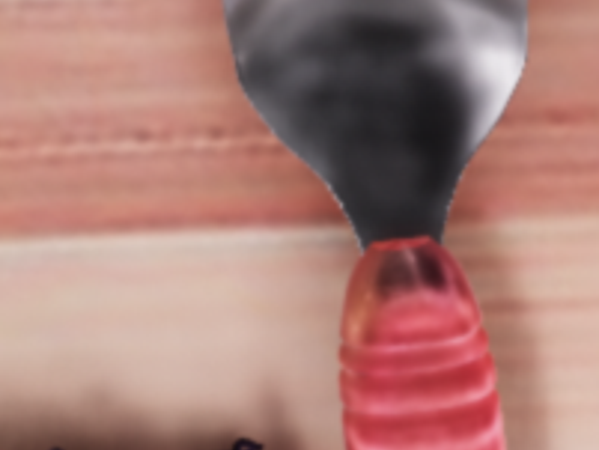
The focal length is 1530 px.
From the lens, pixel x=463, y=305 is about 7 inches away.
From pixel x=546, y=385 to the spoon @ x=374, y=37 it is 2 inches.
Seen from the camera, of the spoon @ x=374, y=37 and pixel x=245, y=448 the further one is pixel x=245, y=448.
Pixel x=400, y=245 lies at roughly 7 inches from the camera.
Pixel x=320, y=296 is at a depth of 7 inches.
